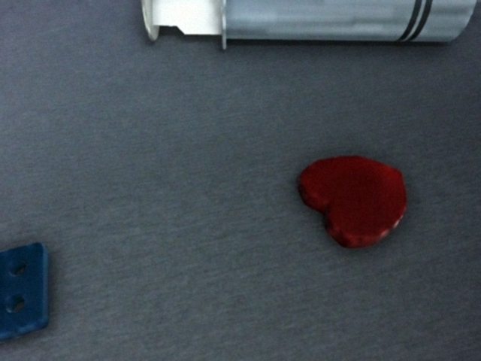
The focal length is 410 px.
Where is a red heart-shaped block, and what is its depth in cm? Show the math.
Pixel: (370, 205)
Endpoints: (328, 157), (388, 233)
Span in the image = sqrt((388 - 328)^2 + (233 - 157)^2) = 97 px
Real span ≈ 5.9 cm
Distance from the camera = focal length * real span / span in the image = 410 * 5.9 / 97 = 24.9 cm
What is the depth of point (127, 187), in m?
0.261
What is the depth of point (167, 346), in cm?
20.3
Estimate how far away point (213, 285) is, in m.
0.222
